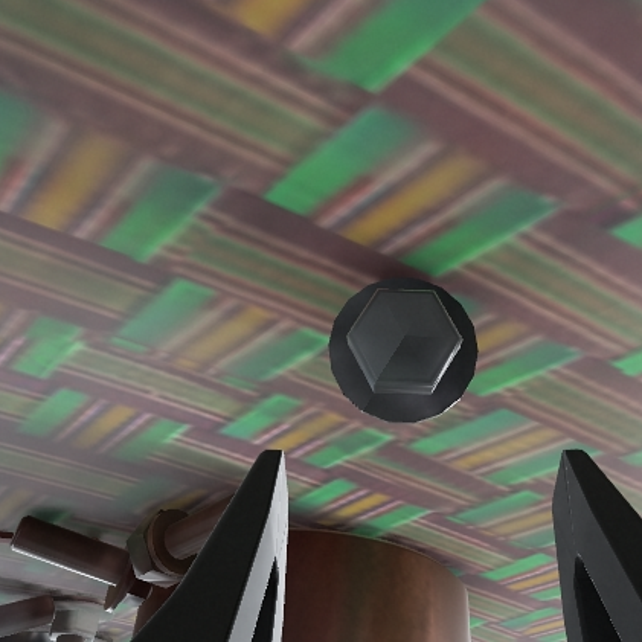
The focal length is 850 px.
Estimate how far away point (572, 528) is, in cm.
11.9
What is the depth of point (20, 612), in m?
0.291
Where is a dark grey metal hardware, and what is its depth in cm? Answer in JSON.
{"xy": [394, 356], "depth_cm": 13.2}
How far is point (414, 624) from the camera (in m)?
0.245
